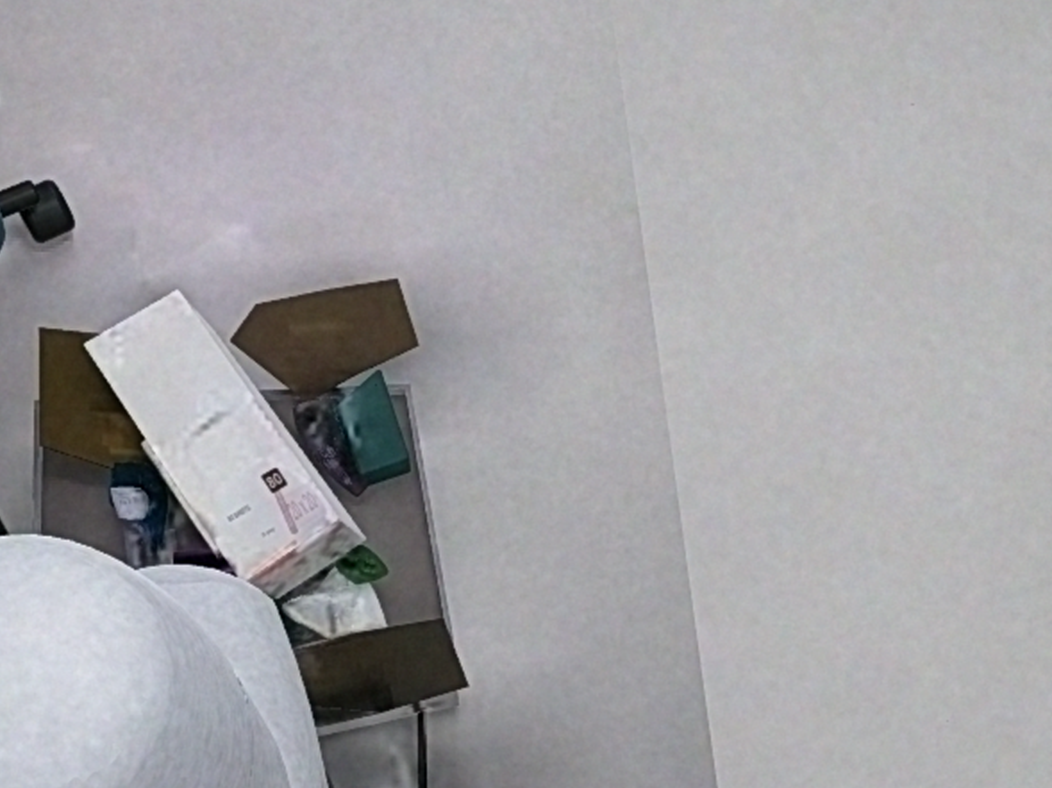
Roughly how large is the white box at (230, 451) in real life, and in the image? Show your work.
Real size ≈ 26.3 cm
Opposite edges: (138, 312), (313, 575)
Size in the image = sqrt((313 - 138)^2 + (575 - 312)^2) = 316 px
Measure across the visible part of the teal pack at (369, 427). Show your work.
Real size ≈ 8.3 cm
Opposite edges: (356, 387), (387, 479)
Size in the image = sqrt((387 - 356)^2 + (479 - 387)^2) = 97 px
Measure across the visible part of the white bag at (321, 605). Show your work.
Real size ≈ 7.2 cm
Opposite edges: (285, 612), (374, 595)
Size in the image = sqrt((374 - 285)^2 + (612 - 595)^2) = 91 px
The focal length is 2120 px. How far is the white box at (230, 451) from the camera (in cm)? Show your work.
Distance = focal length * real size / size in the image = 2120 * 26.3 / 316 = 176.4 cm
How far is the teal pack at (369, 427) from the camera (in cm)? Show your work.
Distance = focal length * real size / size in the image = 2120 * 8.3 / 97 = 181.4 cm
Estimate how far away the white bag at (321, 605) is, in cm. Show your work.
Distance = focal length * real size / size in the image = 2120 * 7.2 / 91 = 167.7 cm
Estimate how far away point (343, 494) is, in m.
1.82
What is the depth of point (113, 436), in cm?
177.3
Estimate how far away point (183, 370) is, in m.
1.73
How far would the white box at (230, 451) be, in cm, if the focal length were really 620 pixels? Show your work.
Distance = focal length * real size / size in the image = 620 * 26.3 / 316 = 51.6 cm
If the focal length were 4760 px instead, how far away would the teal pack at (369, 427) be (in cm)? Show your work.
Distance = focal length * real size / size in the image = 4760 * 8.3 / 97 = 407.3 cm
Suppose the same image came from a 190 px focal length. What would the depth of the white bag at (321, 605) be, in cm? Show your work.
Distance = focal length * real size / size in the image = 190 * 7.2 / 91 = 15.0 cm
